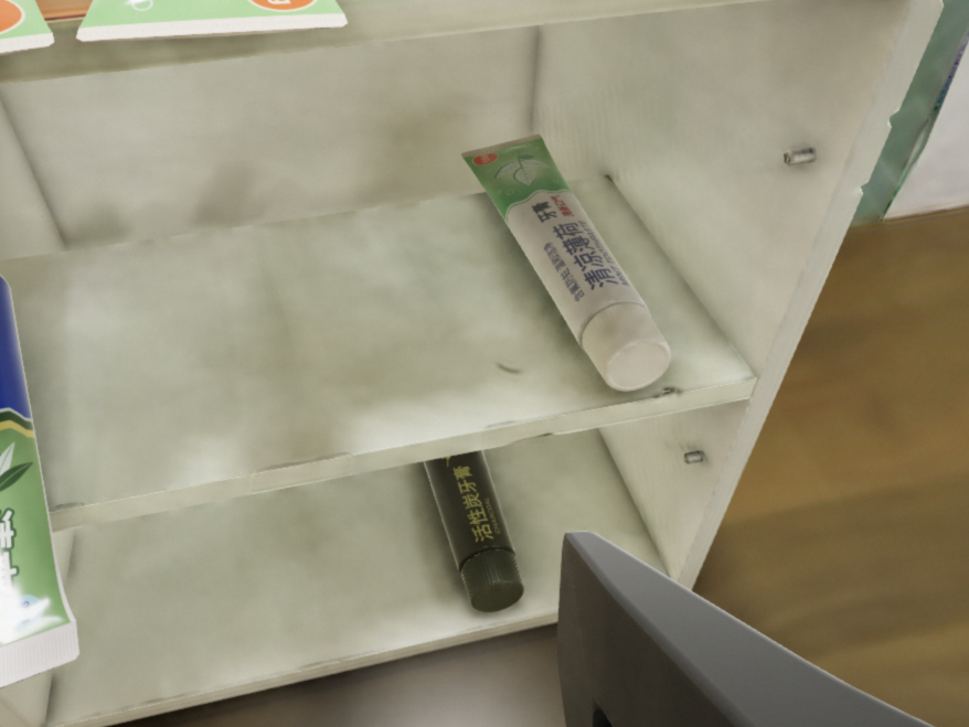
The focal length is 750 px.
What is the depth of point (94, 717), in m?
0.334
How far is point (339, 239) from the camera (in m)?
0.339
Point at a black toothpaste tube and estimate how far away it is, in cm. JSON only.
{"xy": [483, 520], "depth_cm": 37.2}
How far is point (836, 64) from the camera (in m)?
0.208
